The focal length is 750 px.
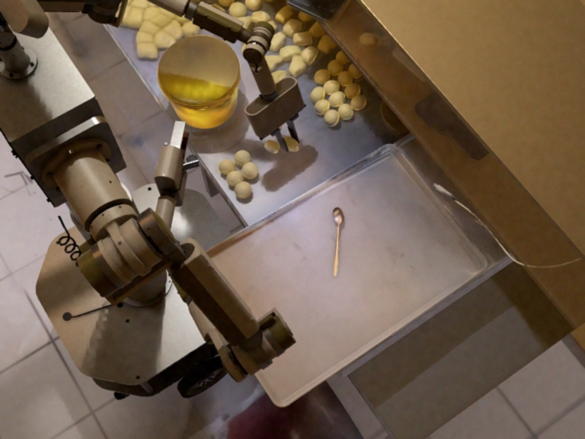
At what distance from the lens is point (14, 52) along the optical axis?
1.274 meters

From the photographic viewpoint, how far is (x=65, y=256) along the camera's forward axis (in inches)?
96.36

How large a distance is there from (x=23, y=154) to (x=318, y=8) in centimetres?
91.6

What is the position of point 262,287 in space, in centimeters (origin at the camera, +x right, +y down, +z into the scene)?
(-7.1, 16.1, 177.9)

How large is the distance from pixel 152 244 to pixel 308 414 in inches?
58.98

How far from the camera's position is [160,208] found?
5.643 ft

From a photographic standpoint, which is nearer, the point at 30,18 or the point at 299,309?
the point at 30,18

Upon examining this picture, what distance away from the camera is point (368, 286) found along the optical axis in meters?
1.788

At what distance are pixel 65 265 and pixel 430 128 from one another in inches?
50.92

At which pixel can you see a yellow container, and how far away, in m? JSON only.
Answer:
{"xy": [186, 71], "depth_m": 1.964}

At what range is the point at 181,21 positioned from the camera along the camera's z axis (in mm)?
2193

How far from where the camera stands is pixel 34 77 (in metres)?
1.318

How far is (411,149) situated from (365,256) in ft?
1.064

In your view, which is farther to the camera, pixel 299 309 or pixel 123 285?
pixel 299 309

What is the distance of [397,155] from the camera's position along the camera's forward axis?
6.309 feet

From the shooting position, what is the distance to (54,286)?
240.8 centimetres

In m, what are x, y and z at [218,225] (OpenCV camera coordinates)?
(-0.242, 0.021, 2.487)

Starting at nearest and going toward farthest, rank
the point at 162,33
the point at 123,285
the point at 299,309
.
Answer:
the point at 123,285, the point at 299,309, the point at 162,33
